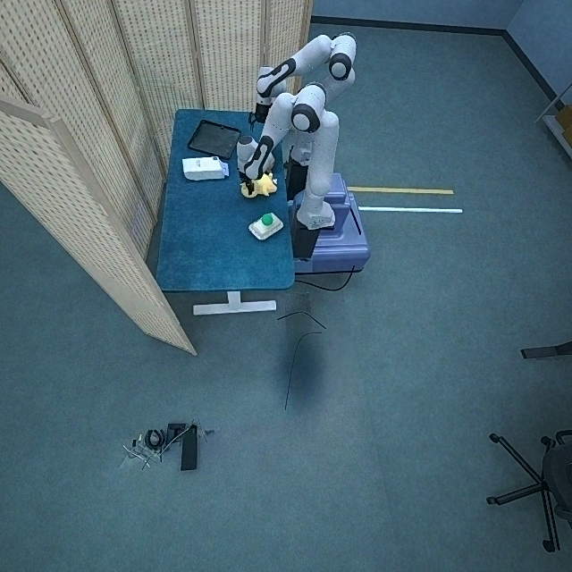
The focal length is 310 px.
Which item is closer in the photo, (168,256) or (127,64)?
(168,256)

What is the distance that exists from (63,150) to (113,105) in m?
1.44

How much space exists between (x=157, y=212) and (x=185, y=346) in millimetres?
1220

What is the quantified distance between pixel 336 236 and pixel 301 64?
105.7cm

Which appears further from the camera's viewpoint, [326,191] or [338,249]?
[338,249]

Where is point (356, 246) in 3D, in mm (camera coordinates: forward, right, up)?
(2203, 494, 280)

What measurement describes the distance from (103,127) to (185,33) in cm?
91.6

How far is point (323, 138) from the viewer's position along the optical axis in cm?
130.2

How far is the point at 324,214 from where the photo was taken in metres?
1.74

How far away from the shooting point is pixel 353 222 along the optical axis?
2.31 m

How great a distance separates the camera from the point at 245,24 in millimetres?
2104

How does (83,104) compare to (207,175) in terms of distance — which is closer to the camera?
(83,104)

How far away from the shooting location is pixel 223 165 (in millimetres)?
1920

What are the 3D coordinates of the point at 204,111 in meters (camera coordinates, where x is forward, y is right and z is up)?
(2.161, -0.565, 1.207)

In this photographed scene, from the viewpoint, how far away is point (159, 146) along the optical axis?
2491 millimetres

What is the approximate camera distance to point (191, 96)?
2373mm

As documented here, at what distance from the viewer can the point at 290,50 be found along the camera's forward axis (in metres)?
2.51
